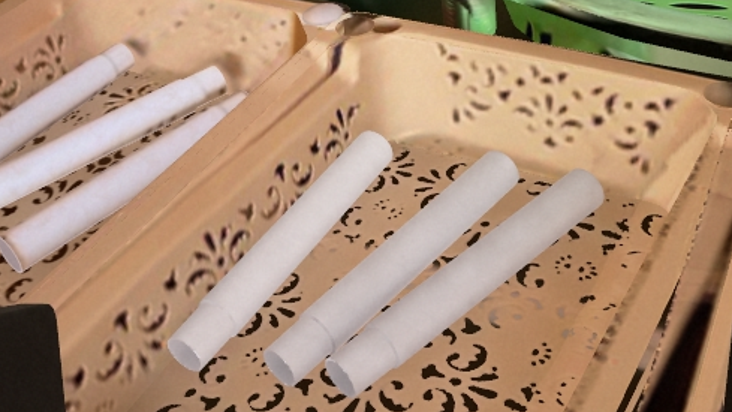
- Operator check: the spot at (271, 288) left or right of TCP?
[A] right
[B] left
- B
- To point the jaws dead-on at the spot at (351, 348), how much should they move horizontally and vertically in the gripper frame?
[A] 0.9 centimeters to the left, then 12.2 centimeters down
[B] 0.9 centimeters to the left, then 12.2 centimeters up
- A
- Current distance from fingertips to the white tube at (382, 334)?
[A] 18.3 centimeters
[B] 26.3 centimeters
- B
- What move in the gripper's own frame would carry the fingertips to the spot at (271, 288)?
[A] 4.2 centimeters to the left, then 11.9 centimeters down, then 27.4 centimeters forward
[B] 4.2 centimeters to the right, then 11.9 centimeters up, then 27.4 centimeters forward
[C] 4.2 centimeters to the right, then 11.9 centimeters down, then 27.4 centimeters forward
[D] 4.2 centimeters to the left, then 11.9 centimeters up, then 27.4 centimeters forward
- A
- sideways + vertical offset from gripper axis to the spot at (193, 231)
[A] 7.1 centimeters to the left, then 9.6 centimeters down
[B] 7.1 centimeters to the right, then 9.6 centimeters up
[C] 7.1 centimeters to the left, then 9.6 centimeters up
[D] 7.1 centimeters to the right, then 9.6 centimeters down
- A
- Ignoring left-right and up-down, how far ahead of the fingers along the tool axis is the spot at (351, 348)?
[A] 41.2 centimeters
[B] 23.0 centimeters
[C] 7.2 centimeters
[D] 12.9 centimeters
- B
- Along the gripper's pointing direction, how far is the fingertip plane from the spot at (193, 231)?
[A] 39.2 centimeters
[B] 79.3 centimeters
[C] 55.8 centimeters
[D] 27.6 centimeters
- D
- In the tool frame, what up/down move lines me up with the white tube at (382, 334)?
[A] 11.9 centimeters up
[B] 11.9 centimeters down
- B
